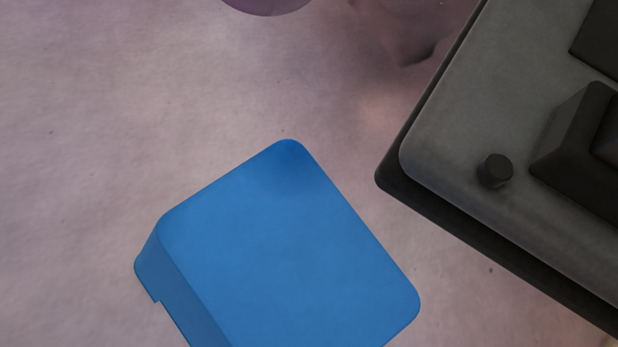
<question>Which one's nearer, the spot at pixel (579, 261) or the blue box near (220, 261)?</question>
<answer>The blue box near (220, 261), by the look of it.</answer>
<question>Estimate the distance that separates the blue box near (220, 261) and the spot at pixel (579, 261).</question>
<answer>I'd say 47.5 cm.</answer>
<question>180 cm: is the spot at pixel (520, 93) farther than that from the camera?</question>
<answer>nope</answer>
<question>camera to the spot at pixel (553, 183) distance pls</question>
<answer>Around 69.6 cm.</answer>
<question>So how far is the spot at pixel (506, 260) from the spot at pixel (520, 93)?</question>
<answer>Close to 24.7 cm.</answer>
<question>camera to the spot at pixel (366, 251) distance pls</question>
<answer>Its depth is about 59.9 cm.</answer>
